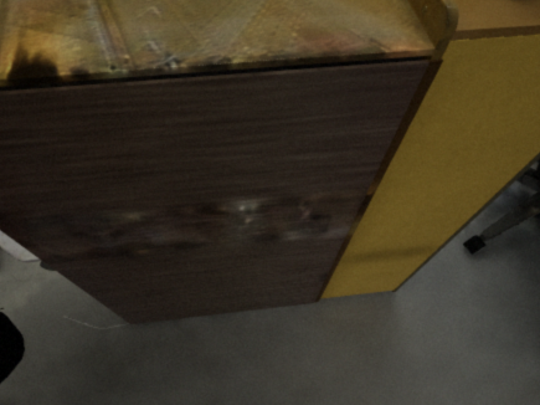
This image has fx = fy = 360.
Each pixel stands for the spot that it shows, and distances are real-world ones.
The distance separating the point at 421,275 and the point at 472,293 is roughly 17.3 cm.
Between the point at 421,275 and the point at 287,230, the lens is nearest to the point at 287,230.
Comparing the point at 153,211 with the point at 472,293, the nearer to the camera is the point at 153,211.
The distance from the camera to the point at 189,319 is 120.2 cm.
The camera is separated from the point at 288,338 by 118.2 cm.
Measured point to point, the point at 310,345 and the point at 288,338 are 7.4 cm apart.
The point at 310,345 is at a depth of 117.3 cm.
